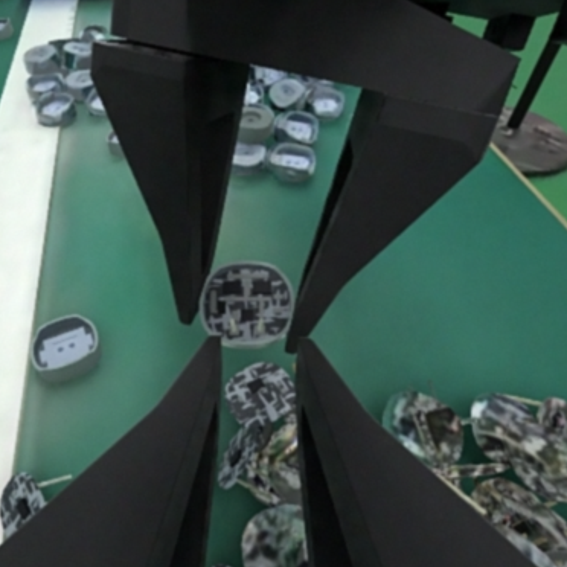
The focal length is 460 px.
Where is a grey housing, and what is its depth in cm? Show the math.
Pixel: (63, 351)
Edge pixels: (51, 321), (79, 375)
Size in the image = √((79 - 51)² + (375 - 321)²) = 61 px
Physical size ≈ 2.8 cm
Depth = focal length × physical size / size in the image = 460 × 2.8 / 61 = 21.1 cm
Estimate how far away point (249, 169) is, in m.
0.293
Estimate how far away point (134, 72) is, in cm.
8.4
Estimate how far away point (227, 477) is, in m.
0.165
